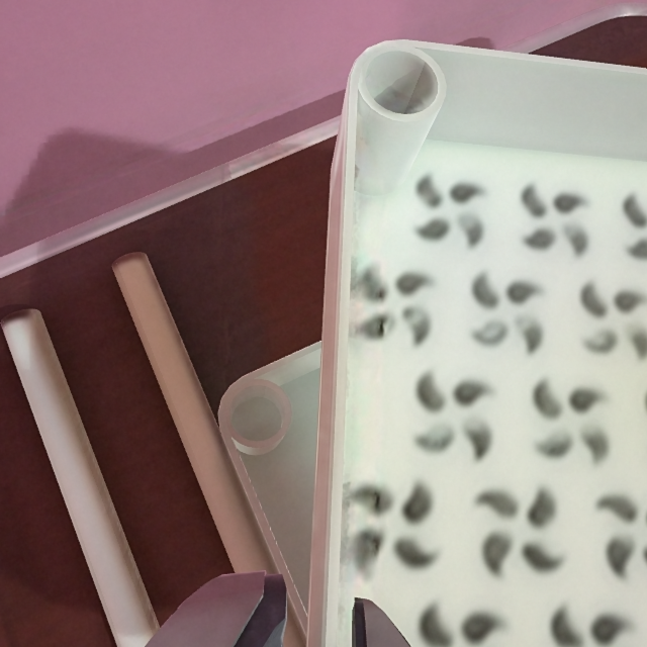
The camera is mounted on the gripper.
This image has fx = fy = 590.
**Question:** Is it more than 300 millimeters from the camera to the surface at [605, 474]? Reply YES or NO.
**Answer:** NO

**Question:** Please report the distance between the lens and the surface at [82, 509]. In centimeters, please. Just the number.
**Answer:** 21.9

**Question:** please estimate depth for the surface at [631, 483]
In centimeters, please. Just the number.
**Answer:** 12.7

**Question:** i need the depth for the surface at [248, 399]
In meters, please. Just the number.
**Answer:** 0.173

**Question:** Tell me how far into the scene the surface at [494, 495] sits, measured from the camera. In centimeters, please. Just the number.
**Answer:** 12.3

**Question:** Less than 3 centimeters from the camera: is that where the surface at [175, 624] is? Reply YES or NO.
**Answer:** NO

